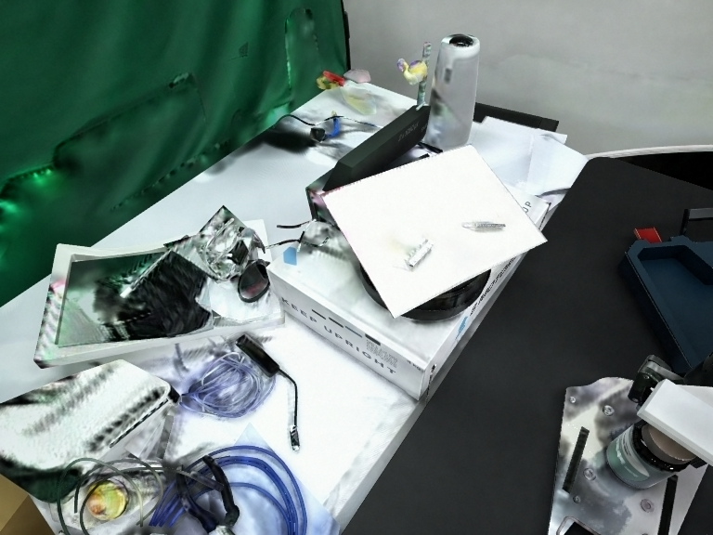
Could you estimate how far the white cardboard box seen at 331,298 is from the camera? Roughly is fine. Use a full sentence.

From where the picture was taken, the white cardboard box seen at 331,298 is about 70 cm away.

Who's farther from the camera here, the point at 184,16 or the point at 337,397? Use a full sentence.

Of the two, the point at 184,16 and the point at 337,397, the farther is the point at 184,16.

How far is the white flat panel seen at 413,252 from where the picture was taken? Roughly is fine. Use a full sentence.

The camera sees the white flat panel seen at 413,252 at a depth of 64 cm.

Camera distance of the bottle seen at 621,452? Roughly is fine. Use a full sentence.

The photo places the bottle seen at 621,452 at a depth of 55 cm.

